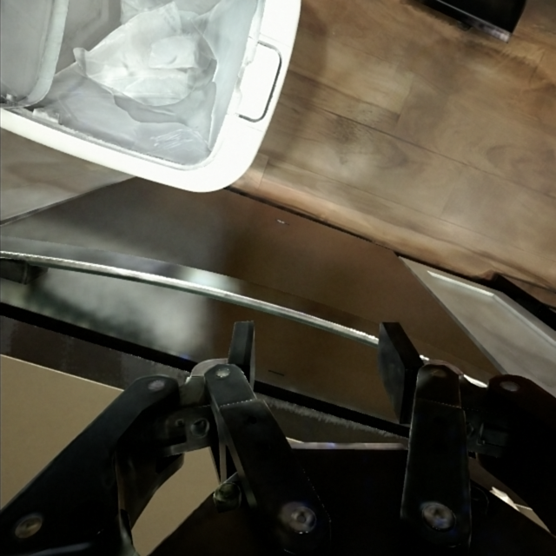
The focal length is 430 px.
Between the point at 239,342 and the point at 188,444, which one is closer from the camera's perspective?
the point at 188,444

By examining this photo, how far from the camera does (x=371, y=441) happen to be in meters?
0.303

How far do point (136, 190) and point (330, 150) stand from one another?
553 millimetres

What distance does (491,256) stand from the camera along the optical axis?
118.9cm

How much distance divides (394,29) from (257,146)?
0.683 m

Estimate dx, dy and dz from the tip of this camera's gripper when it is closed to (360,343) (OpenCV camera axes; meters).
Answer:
(0.075, 0.047, 0.295)

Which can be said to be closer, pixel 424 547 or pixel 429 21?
pixel 424 547

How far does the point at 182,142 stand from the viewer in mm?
599

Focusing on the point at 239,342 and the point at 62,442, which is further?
the point at 62,442

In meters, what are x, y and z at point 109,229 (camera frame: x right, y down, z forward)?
(-0.205, -0.058, 0.516)

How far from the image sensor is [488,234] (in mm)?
1167

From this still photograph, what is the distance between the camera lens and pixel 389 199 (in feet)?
3.723

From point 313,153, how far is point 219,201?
34.4 cm

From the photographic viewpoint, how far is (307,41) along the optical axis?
3.313 feet

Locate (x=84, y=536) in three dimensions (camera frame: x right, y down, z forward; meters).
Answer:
(-0.034, 0.046, 0.076)

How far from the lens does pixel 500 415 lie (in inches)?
4.66

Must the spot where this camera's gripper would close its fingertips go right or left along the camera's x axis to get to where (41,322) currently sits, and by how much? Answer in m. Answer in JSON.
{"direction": "left", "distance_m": 0.192}

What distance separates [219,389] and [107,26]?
0.906 meters

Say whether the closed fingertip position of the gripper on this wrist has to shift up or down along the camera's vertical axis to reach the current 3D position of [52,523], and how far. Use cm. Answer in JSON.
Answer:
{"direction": "down", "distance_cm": 2.0}

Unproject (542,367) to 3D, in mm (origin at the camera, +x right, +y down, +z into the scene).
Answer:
(408, 139, 657)

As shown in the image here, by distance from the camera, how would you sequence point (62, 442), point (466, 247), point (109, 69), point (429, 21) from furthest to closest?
1. point (466, 247)
2. point (429, 21)
3. point (109, 69)
4. point (62, 442)

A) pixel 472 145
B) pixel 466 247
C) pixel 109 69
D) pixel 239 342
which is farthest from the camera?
pixel 466 247

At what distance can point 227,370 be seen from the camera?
12.8 cm

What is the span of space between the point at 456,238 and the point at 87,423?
3.631 ft

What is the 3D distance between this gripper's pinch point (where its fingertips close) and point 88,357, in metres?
0.176

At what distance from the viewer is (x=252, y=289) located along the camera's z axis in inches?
14.37

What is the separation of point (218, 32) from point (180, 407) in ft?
2.083
